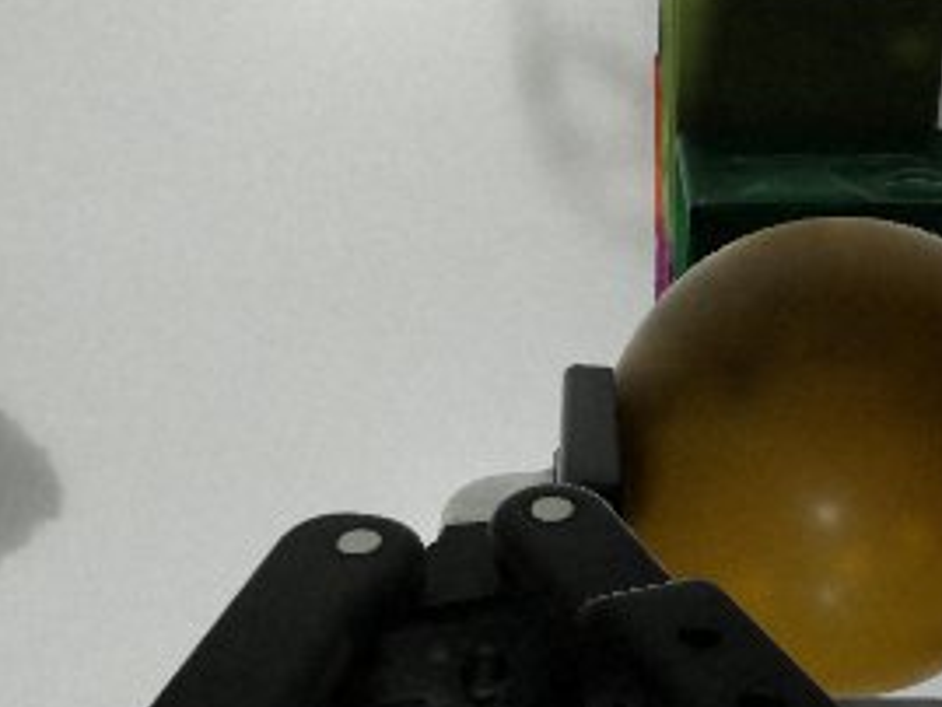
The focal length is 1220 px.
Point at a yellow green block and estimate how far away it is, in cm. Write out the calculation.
Position in the image: (800, 19)
Edge pixels: (661, 98), (941, 98)
Size in the image = 941 - 661 = 280 px
Actual size ~ 5.5 cm
Depth = focal length * actual size / size in the image = 1220 * 5.5 / 280 = 24.0 cm
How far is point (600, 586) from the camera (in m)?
0.108
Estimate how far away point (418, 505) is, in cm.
40.6
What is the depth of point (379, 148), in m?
0.361
